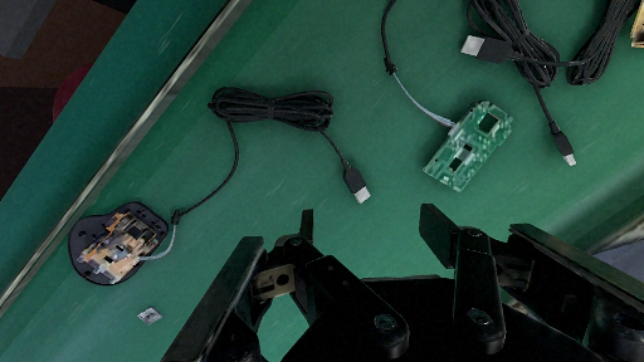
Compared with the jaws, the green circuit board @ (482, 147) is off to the right.
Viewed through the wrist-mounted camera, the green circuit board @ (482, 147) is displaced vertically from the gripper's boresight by 0.032 metres up.
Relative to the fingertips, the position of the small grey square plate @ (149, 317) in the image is lower.
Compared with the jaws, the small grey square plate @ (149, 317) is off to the left.
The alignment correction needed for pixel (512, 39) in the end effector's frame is 0.121 metres to the right and 0.117 metres up.
